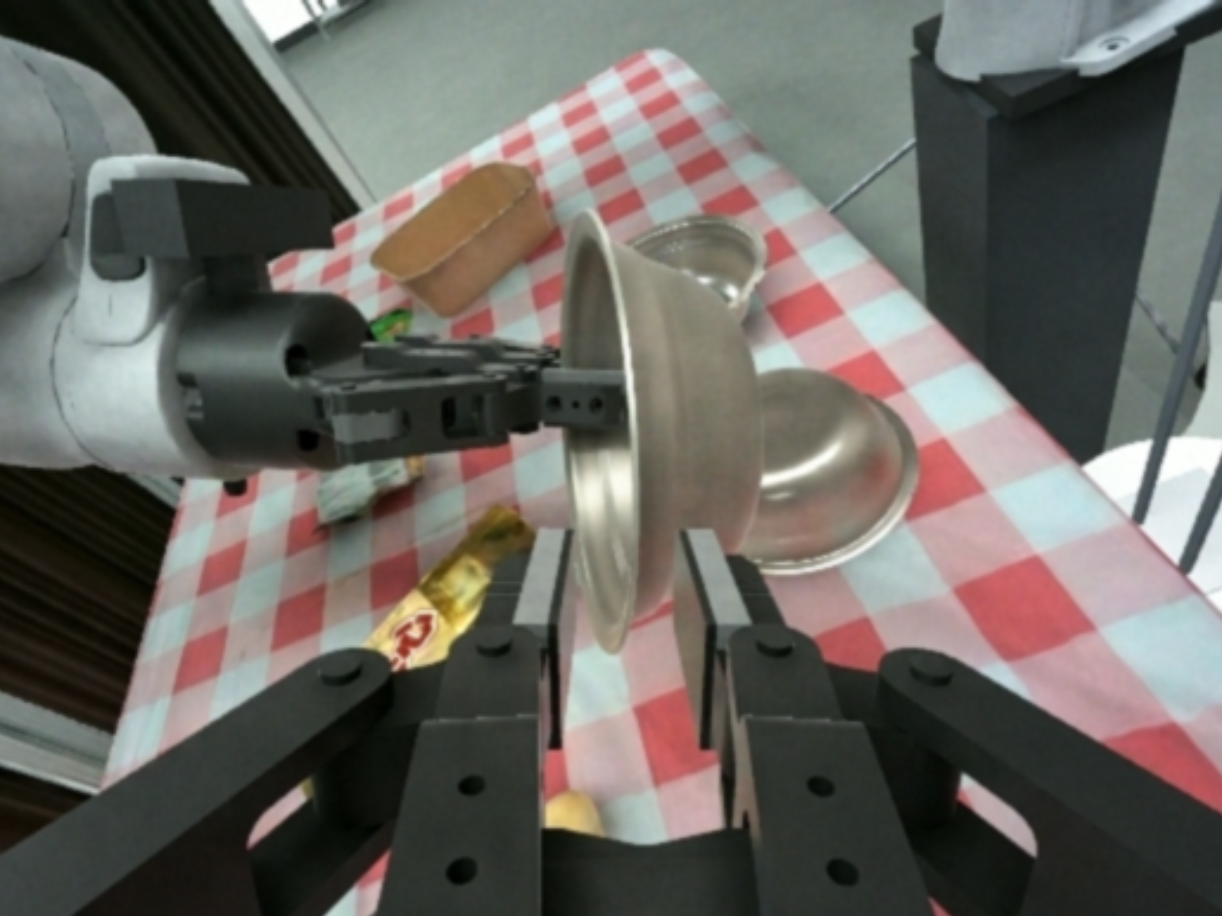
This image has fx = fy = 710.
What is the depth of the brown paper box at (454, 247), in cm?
62.8
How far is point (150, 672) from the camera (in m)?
0.503
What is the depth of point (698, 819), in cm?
30.6
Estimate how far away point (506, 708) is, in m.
0.082
